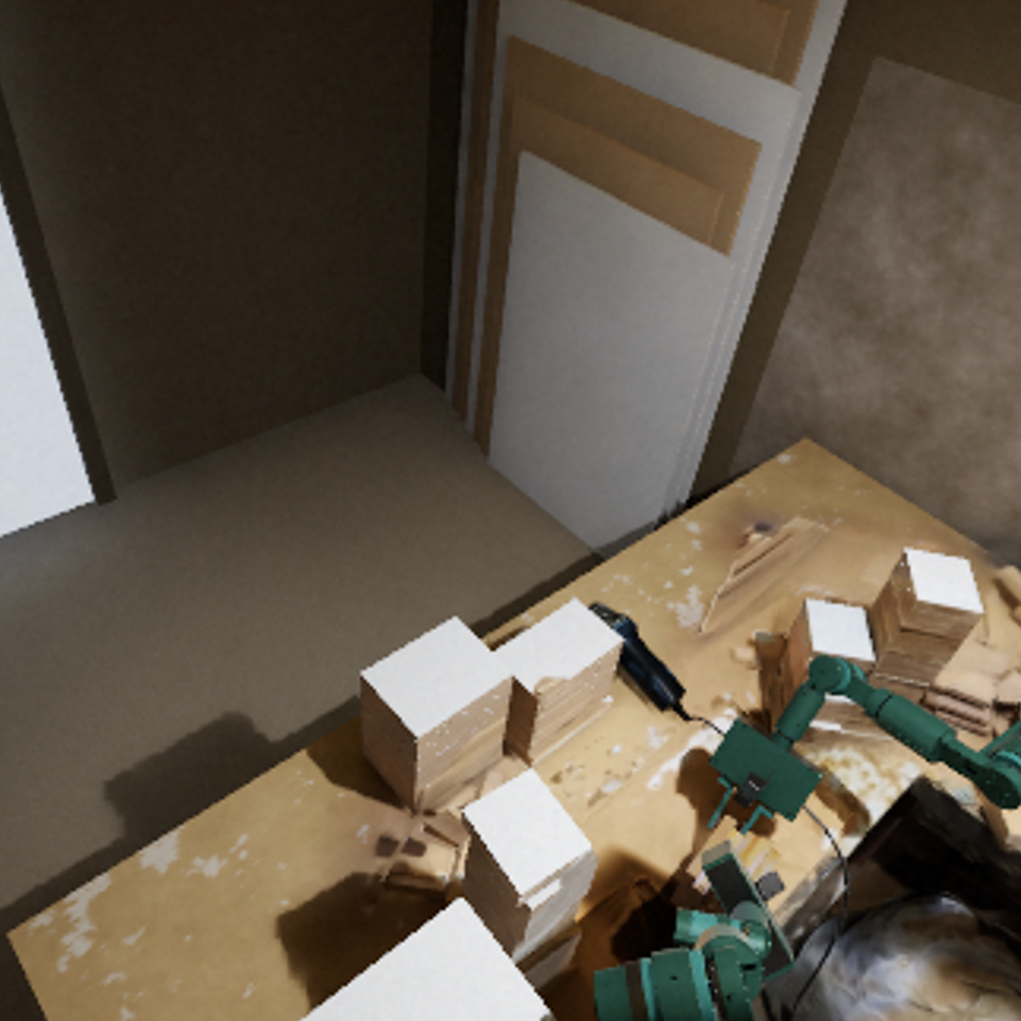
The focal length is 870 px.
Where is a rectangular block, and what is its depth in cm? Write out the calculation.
Location: (545, 839)
Opposite edges: (497, 787), (555, 875)
Span in pixels = sqrt((555 - 497)^2 + (875 - 787)^2) = 105 px
Real span: about 12.3 cm
Depth = focal length * real span / span in pixels = 870 * 12.3 / 105 = 101.9 cm
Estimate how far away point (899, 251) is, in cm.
195.1
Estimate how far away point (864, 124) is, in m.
1.897
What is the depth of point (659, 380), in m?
2.457
